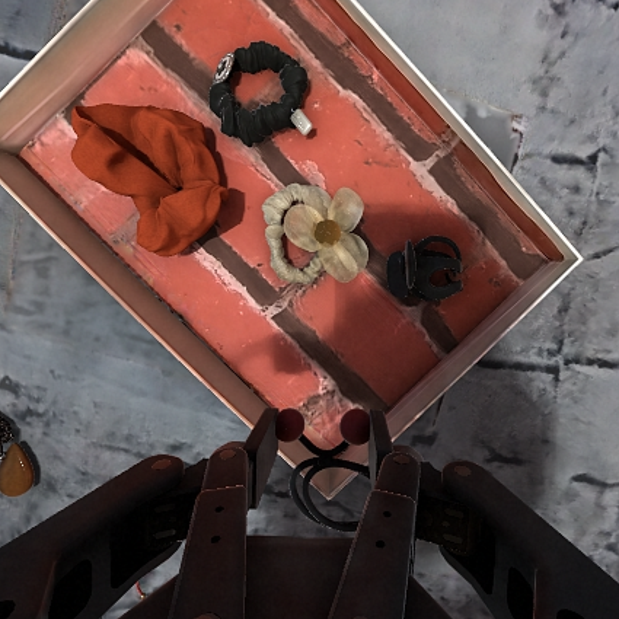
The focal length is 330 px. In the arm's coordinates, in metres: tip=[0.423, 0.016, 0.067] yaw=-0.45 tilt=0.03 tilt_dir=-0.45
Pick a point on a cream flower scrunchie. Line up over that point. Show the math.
Cream flower scrunchie: at (309, 219)
Spot straight below the gripper: (328, 364)
Error right in the picture ≈ -0.016 m
Error up in the picture ≈ 0.107 m
Picture right, in the arm's axes = (cos(yaw), sin(yaw)) = (cos(-0.45), sin(-0.45)) = (0.900, -0.435)
Picture up, in the arm's axes = (-sin(yaw), cos(yaw)) = (0.435, 0.900)
Move = error right · picture right + error up · picture up = -0.016 · (0.900, -0.435) + 0.107 · (0.435, 0.900) = (0.032, 0.103) m
New position = tip + move = (0.423, 0.016) + (0.032, 0.103) = (0.455, 0.119) m
Length of the move = √(0.032² + 0.103²) = 0.108 m
Lined up before the move (within 0.02 m)? 0.108 ≥ 0.02, so no
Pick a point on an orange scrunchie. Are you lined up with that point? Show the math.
Orange scrunchie: at (159, 144)
Spot straight below the gripper: (328, 364)
Error right in the picture ≈ -0.110 m
Error up in the picture ≈ 0.148 m
Picture right, in the arm's axes = (cos(yaw), sin(yaw)) = (cos(-0.45), sin(-0.45)) = (0.900, -0.435)
Picture up, in the arm's axes = (-sin(yaw), cos(yaw)) = (0.435, 0.900)
Move = error right · picture right + error up · picture up = -0.110 · (0.900, -0.435) + 0.148 · (0.435, 0.900) = (-0.035, 0.181) m
New position = tip + move = (0.423, 0.016) + (-0.035, 0.181) = (0.388, 0.197) m
Length of the move = √((-0.035)² + 0.181²) = 0.184 m
Lined up (within 0.02 m)? 0.184 ≥ 0.02, so no
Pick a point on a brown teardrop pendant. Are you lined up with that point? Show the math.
Brown teardrop pendant: at (16, 479)
Spot straight below the gripper: (328, 364)
Error right in the picture ≈ -0.228 m
Error up in the picture ≈ -0.091 m
Picture right, in the arm's axes = (cos(yaw), sin(yaw)) = (cos(-0.45), sin(-0.45)) = (0.900, -0.435)
Picture up, in the arm's axes = (-sin(yaw), cos(yaw)) = (0.435, 0.900)
Move = error right · picture right + error up · picture up = -0.228 · (0.900, -0.435) + (-0.091) · (0.435, 0.900) = (-0.245, 0.017) m
New position = tip + move = (0.423, 0.016) + (-0.245, 0.017) = (0.178, 0.033) m
Length of the move = √((-0.245)² + 0.017²) = 0.246 m
Lined up (within 0.02 m)? 0.246 ≥ 0.02, so no
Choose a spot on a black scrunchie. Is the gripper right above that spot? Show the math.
Black scrunchie: at (220, 98)
Spot straight below the gripper: (328, 364)
Error right in the picture ≈ -0.080 m
Error up in the picture ≈ 0.189 m
Picture right, in the arm's axes = (cos(yaw), sin(yaw)) = (cos(-0.45), sin(-0.45)) = (0.900, -0.435)
Picture up, in the arm's axes = (-sin(yaw), cos(yaw)) = (0.435, 0.900)
Move = error right · picture right + error up · picture up = -0.080 · (0.900, -0.435) + 0.189 · (0.435, 0.900) = (0.010, 0.205) m
New position = tip + move = (0.423, 0.016) + (0.010, 0.205) = (0.433, 0.221) m
Length of the move = √(0.010² + 0.205²) = 0.205 m
Lined up (within 0.02 m)? 0.205 ≥ 0.02, so no
